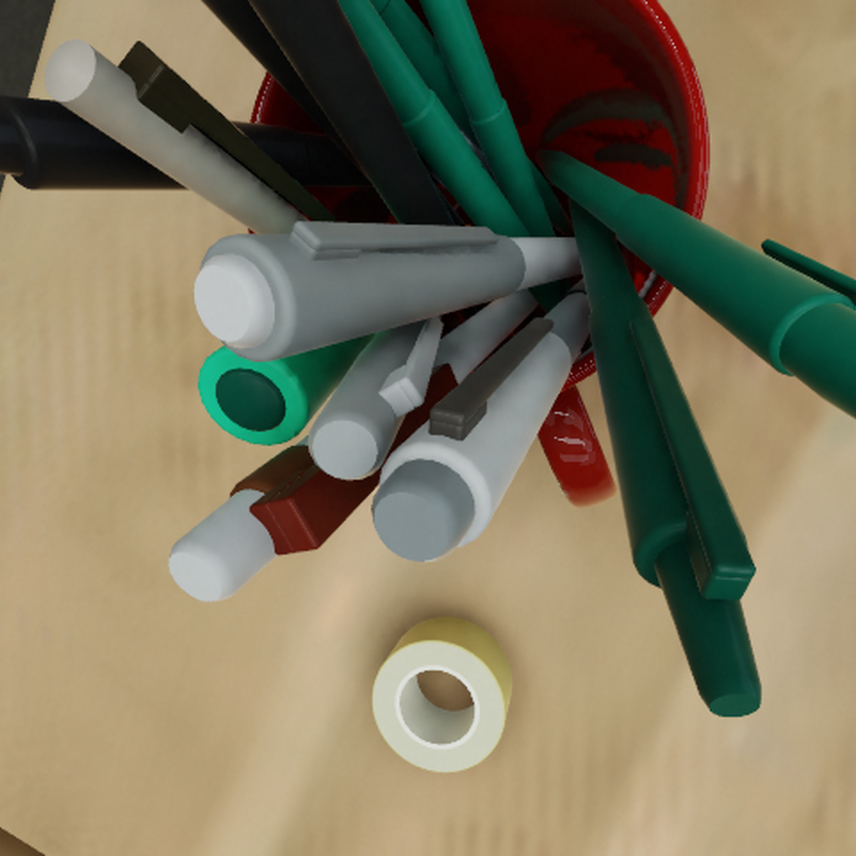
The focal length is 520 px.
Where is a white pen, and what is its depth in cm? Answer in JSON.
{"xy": [139, 95], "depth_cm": 6.3}
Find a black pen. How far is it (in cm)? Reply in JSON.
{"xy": [320, 29], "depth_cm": 6.7}
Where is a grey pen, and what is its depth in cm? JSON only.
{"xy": [236, 280], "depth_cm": 4.1}
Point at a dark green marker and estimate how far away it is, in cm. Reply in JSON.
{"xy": [703, 592], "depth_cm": 3.7}
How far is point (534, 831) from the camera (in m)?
0.186
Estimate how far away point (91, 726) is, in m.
0.212
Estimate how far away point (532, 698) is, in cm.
18.3
